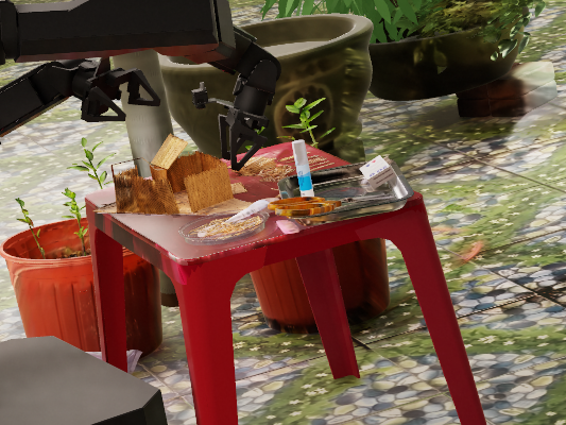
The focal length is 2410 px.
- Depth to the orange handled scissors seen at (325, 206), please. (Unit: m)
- 3.93 m.
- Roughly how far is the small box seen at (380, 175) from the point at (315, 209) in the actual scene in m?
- 0.19 m.
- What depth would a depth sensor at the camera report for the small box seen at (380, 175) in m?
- 4.06 m.
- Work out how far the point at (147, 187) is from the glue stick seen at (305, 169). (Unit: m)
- 0.31 m.
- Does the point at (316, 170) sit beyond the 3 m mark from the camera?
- Yes.
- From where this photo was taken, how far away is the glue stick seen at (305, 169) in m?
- 4.05 m.
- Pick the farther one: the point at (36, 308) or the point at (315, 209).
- The point at (36, 308).
